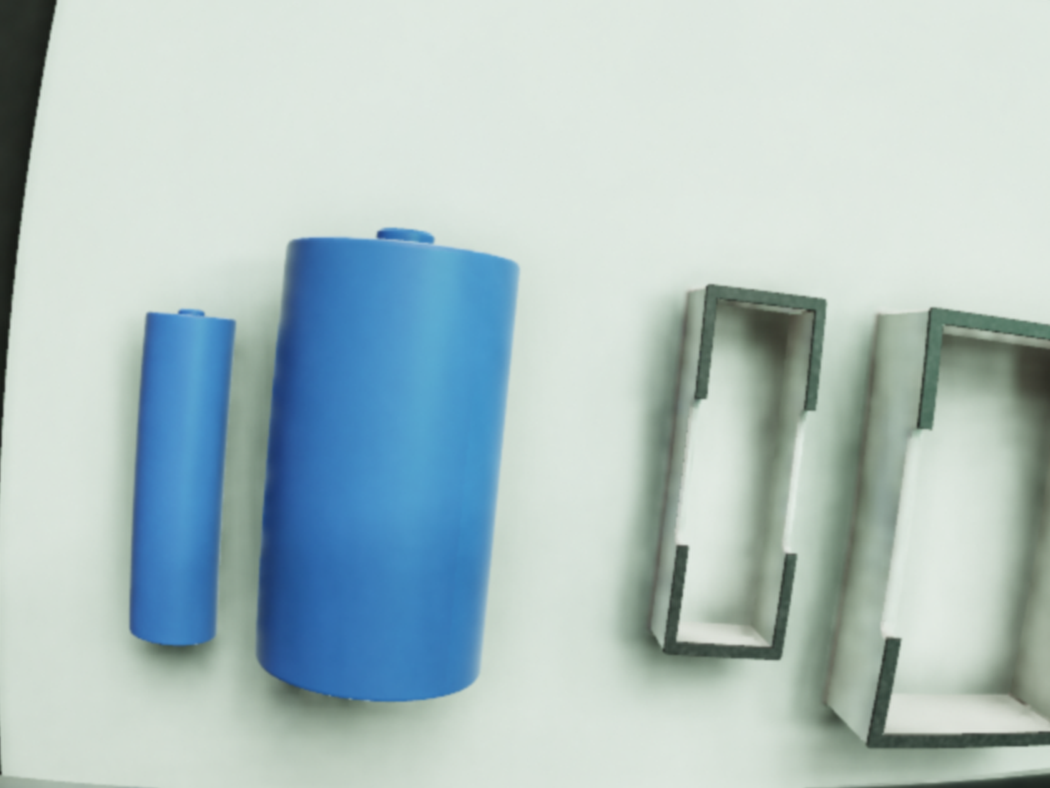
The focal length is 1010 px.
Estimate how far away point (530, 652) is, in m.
0.157
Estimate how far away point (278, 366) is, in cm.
13.0
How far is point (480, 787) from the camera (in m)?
0.157
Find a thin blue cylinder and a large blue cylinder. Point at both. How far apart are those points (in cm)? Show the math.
Thin blue cylinder: at (168, 423), depth ≈ 13.9 cm
Large blue cylinder: at (367, 416), depth ≈ 12.2 cm
Gap across the image ≈ 3.2 cm
Depth gap = 13.9 - 12.2 = 1.7 cm
Straight-line distance = √(gap across the image² + depth gap²) = √(3.2² + 1.7²) = 3.6 cm
